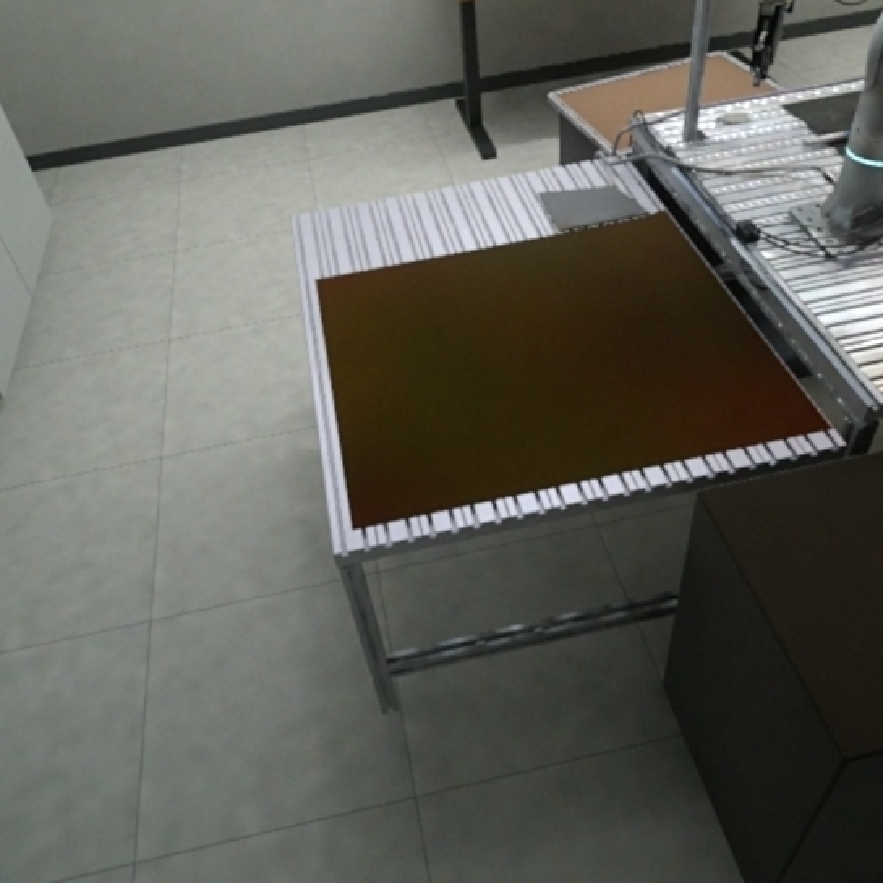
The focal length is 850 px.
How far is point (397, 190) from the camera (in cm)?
367.6
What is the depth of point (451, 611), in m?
2.140
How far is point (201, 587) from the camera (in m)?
2.265
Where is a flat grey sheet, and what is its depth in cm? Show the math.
Pixel: (585, 209)
Endpoints: (547, 212), (638, 203)
Apparent size = √((638 − 547)² + (212 − 203)²) = 91 px
Physical size ≈ 23.5 cm
Distance from the camera = focal length × physical size ÷ apparent size = 850 × 23.5 ÷ 91 = 219.5 cm
